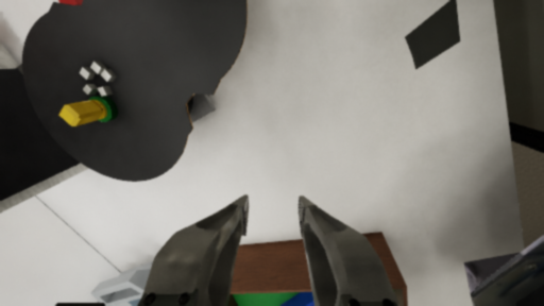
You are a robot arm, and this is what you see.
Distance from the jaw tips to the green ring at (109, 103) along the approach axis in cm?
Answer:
About 6.3 centimeters.
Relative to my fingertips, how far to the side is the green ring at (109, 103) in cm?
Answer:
Left: 15.2 centimeters.
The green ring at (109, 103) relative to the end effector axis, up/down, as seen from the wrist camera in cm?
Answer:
Up: 6.3 centimeters.
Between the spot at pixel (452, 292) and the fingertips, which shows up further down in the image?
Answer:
The spot at pixel (452, 292).
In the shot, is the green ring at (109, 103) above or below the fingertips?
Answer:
Above.
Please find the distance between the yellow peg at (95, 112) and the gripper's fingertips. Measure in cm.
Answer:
About 17.4 centimeters.
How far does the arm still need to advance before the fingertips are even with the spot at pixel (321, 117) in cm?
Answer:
About 14.0 centimeters.
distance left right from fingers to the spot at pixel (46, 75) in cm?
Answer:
Left: 21.4 centimeters.
